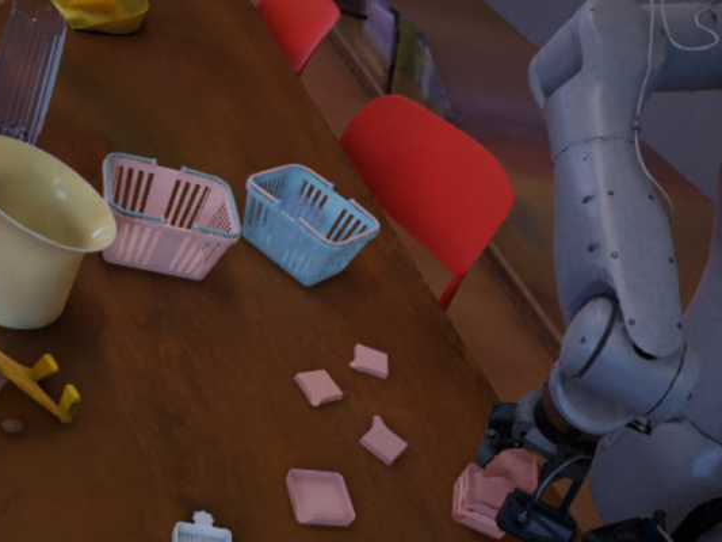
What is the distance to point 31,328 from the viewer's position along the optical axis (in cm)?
102.5

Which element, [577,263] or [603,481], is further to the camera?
[603,481]

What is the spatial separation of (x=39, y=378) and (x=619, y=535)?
0.55 metres

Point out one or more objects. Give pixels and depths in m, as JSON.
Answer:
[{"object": "transparent vase", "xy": [34, 80], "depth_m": 1.183}, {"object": "pink basket", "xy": [163, 249], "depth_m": 1.164}, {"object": "red chair", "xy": [458, 186], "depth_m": 1.818}, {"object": "blue basket", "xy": [297, 260], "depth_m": 1.292}, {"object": "cream container", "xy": [11, 259], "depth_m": 0.966}]

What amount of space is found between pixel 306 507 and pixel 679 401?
0.38m

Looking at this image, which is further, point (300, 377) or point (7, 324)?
point (300, 377)

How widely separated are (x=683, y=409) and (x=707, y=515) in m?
0.12

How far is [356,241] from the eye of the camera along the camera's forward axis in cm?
128.9

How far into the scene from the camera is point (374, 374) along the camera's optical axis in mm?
1212

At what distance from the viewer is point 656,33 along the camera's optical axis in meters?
0.97

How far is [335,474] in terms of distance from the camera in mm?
1025

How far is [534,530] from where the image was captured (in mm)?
903

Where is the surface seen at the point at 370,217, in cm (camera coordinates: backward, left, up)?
(-135.0, -1.3, 7.2)

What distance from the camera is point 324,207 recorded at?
1.38m

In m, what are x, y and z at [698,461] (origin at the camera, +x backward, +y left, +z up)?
(-1.040, -0.351, -0.198)

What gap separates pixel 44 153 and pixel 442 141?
37.22 inches

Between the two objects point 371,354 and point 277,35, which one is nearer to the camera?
point 371,354

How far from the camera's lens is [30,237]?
37.15 inches
